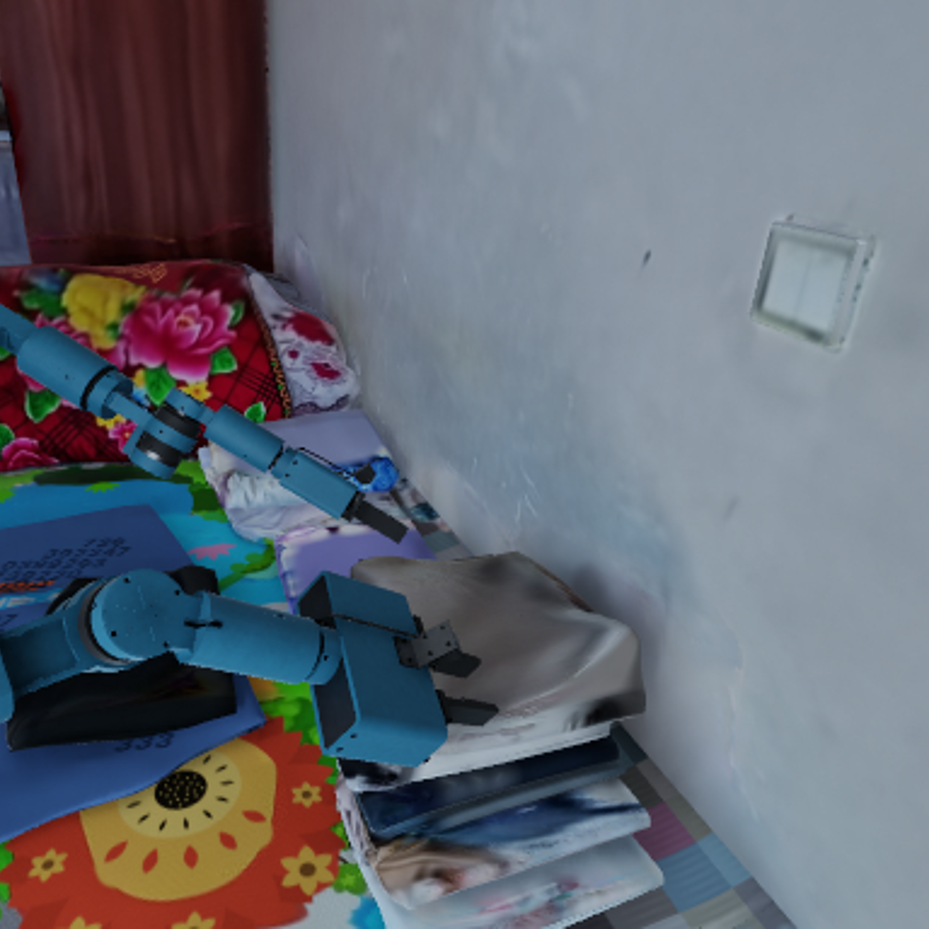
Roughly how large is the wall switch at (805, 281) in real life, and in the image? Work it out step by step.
Actual span ≈ 8.2 cm
Edges: (791, 333), (820, 229)
Span in pixels = √((820 - 791)² + (333 - 229)²) = 108 px
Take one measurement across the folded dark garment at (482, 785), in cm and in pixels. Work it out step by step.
Actual span ≈ 26.8 cm
Edges: (363, 812), (618, 755)
Span in pixels = √((618 - 363)² + (812 - 755)²) = 261 px
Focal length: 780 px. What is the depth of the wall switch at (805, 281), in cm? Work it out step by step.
Depth = focal length · actual span / span in pixels = 780 · 8.2 / 108 = 59.2 cm
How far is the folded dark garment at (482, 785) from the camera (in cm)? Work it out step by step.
Depth = focal length · actual span / span in pixels = 780 · 26.8 / 261 = 80.1 cm
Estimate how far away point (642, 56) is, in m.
0.773
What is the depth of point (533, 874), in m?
0.711
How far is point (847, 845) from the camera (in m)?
0.675
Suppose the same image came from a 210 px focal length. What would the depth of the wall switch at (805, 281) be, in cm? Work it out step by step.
Depth = focal length · actual span / span in pixels = 210 · 8.2 / 108 = 15.9 cm
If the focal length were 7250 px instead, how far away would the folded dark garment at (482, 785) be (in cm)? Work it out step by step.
Depth = focal length · actual span / span in pixels = 7250 · 26.8 / 261 = 744.4 cm
